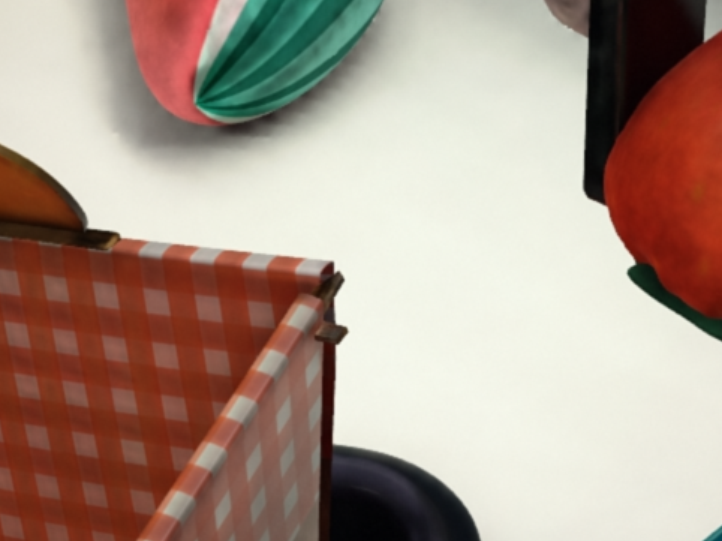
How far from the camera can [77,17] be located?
92.2 cm

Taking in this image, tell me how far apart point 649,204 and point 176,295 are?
118mm

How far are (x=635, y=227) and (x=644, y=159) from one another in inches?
0.40

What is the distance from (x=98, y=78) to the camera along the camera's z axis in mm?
900

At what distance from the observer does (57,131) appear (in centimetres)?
88.3

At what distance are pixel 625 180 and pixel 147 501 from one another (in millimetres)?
145

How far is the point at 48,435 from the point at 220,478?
8.4cm

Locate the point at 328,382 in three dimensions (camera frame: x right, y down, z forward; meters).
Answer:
(-0.006, 0.020, 0.607)

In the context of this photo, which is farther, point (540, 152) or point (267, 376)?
point (540, 152)

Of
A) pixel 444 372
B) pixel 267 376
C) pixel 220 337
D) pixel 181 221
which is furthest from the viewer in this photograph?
pixel 181 221

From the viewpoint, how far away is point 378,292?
0.82 meters

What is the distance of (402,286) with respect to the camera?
82.4cm

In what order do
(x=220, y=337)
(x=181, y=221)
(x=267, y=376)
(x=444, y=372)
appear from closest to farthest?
(x=267, y=376)
(x=220, y=337)
(x=444, y=372)
(x=181, y=221)

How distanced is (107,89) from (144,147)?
2.8 cm

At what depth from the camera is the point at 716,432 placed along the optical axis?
2.545 feet

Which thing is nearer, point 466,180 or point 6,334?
point 6,334

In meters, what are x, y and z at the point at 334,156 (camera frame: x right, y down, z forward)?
(-0.007, -0.028, 0.866)

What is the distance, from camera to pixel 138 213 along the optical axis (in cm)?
85.4

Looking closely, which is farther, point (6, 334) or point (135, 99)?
point (135, 99)

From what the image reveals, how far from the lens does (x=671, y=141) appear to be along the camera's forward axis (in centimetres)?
51.3

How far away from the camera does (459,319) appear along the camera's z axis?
0.81 m

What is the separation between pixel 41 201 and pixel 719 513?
0.21 metres

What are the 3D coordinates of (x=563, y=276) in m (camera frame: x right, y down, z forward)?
(0.048, 0.001, 0.822)
